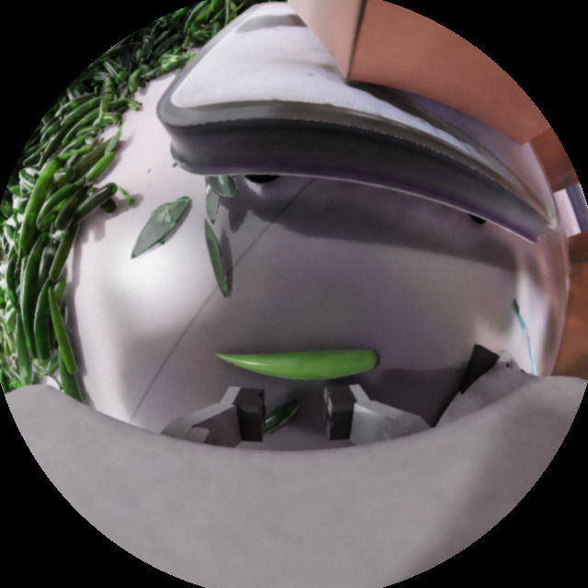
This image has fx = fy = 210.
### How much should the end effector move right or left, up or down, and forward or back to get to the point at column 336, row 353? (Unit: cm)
right 2.8, up 0.6 and forward 4.8

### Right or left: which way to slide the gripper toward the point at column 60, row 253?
left

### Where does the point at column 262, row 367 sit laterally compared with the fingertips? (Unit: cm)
left 2.0

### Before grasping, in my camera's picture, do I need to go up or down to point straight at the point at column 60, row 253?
up

